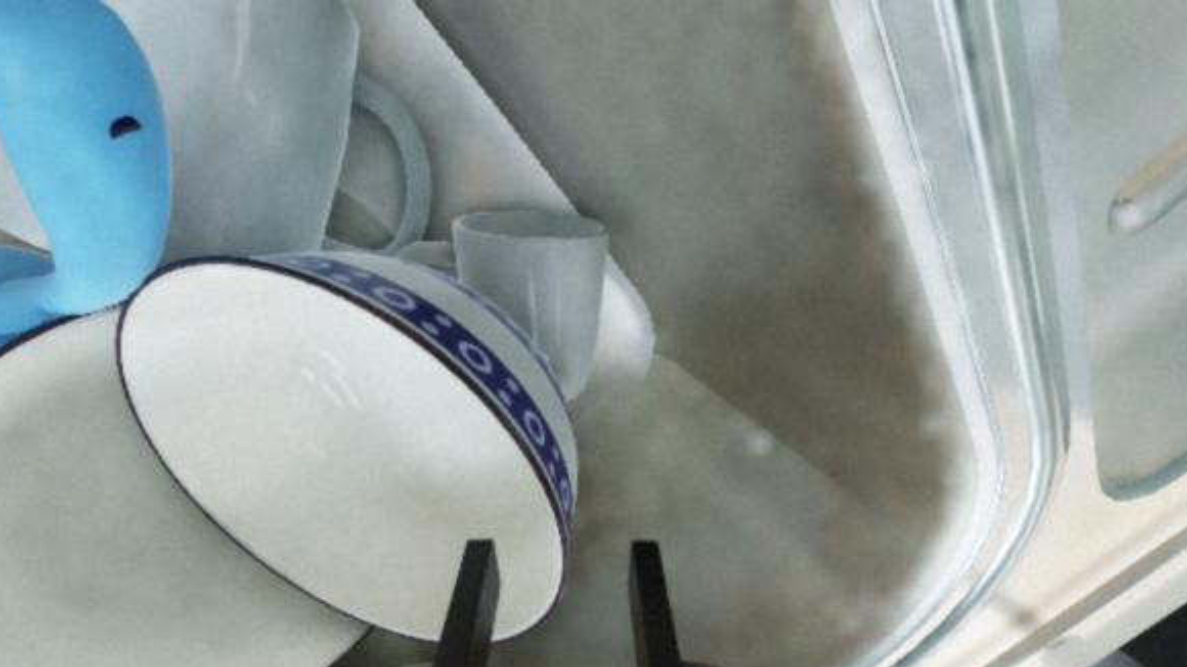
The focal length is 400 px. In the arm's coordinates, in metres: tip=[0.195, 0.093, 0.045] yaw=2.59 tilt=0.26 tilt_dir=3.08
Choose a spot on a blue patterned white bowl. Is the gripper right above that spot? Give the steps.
Blue patterned white bowl: at (377, 404)
Where the gripper would land: (559, 543)
Gap right in the image ~ -0.070 m
Gap up in the image ~ 0.001 m
Image right, in the arm's axes = (cos(yaw), sin(yaw)) = (cos(2.59), sin(2.59)) = (-0.852, 0.524)
Image up, in the arm's axes = (-sin(yaw), cos(yaw)) = (-0.524, -0.852)
Move = gap right * image right + gap up * image up = -0.070 * (-0.852, 0.524) + 0.001 * (-0.524, -0.852) = (0.059, -0.038) m
Target = tip + move = (0.195, 0.093) + (0.059, -0.038) = (0.254, 0.055) m
Distance to move = sqrt(0.059**2 + (-0.038)**2) = 0.070 m
Lined up (within 0.02 m)? 0.070 >= 0.02, so no
